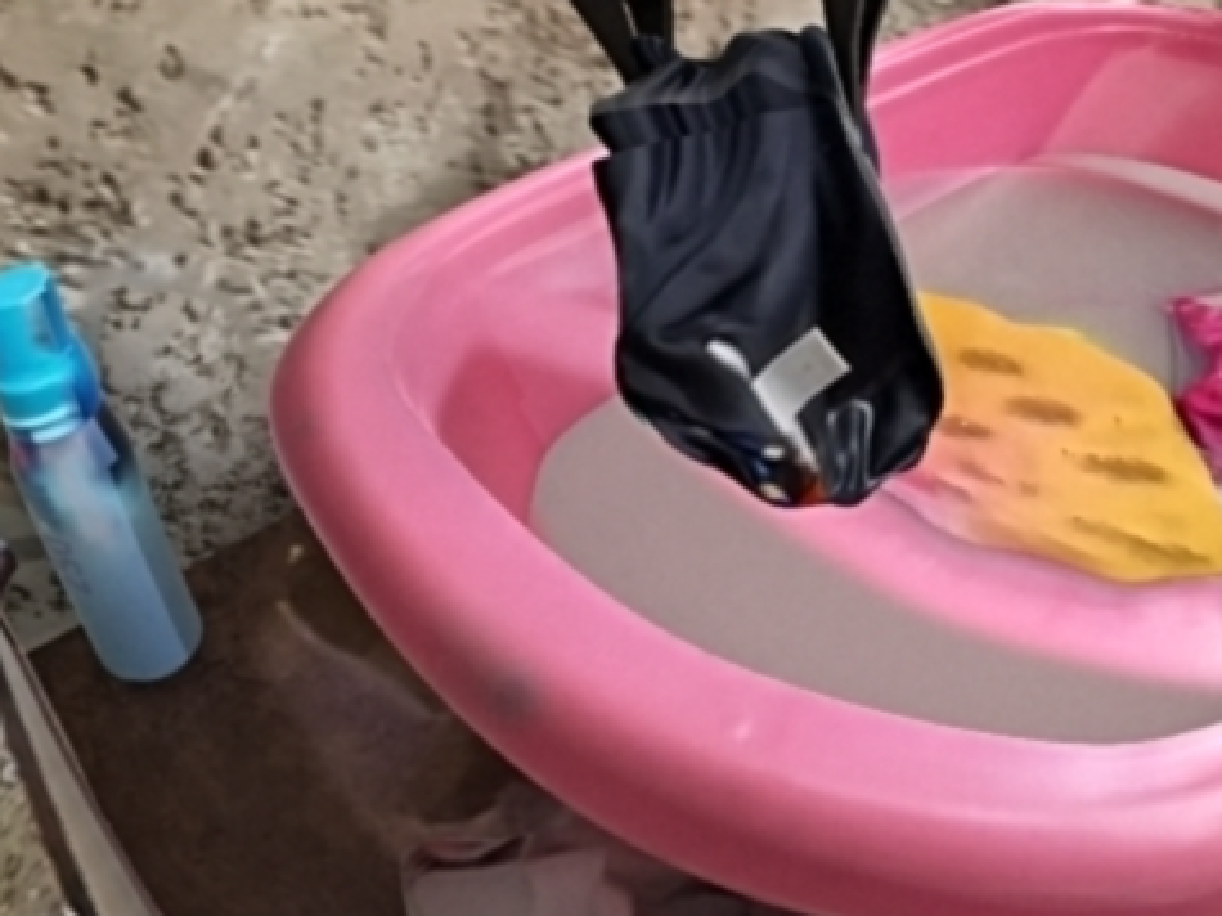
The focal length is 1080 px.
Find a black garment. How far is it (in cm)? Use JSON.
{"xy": [749, 227], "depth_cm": 31.9}
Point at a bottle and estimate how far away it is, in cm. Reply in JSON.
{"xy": [60, 490], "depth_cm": 40.6}
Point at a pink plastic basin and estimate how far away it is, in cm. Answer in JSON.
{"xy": [1128, 762], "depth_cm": 21.8}
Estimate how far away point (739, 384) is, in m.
0.316
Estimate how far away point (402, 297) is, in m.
0.407
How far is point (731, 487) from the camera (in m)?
0.483
